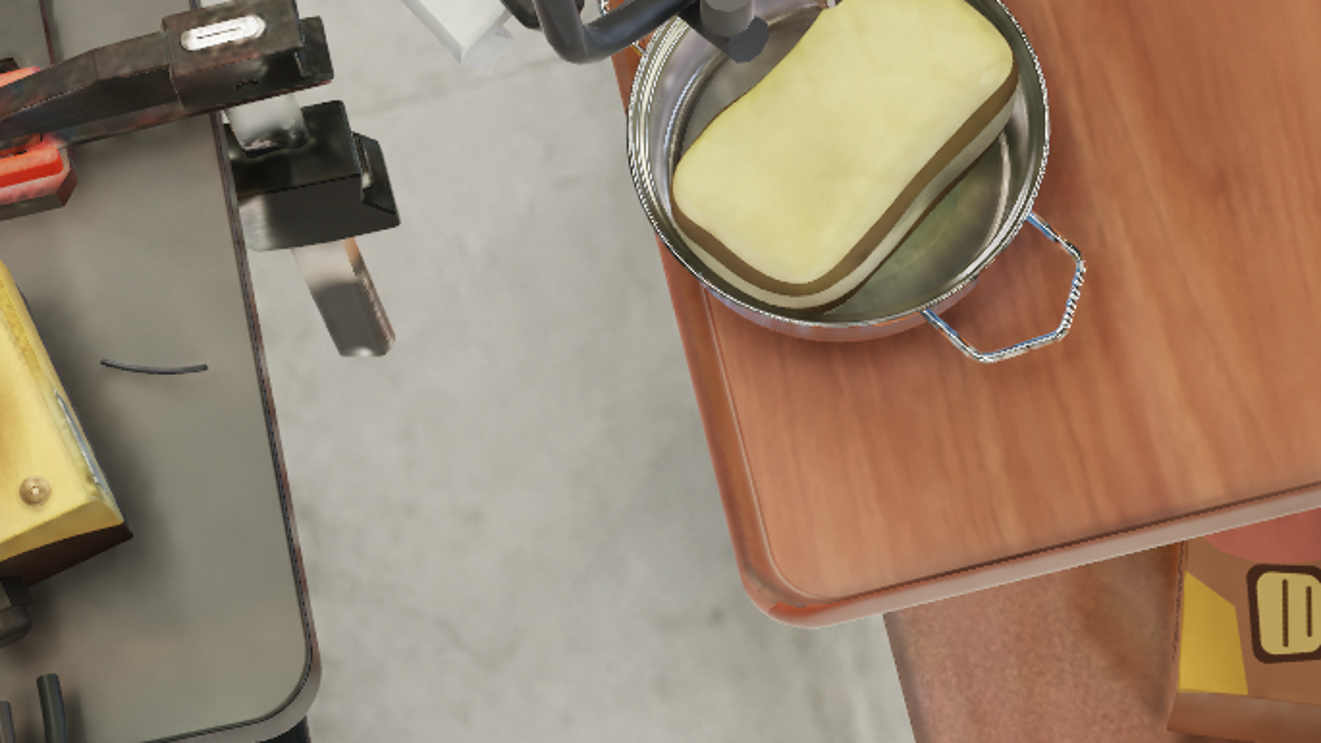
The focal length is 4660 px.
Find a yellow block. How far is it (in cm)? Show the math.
Location: (808, 168)
Edges: (715, 273), (977, 11)
Apparent span = sqrt((977 - 715)^2 + (273 - 11)^2) = 371 px
True span ≈ 8.6 cm
Distance from the camera = focal length * true span / apparent span = 4660 * 8.6 / 371 = 108.0 cm
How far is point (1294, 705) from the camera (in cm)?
171.6
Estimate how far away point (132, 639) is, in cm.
115.4
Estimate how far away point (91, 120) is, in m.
1.173
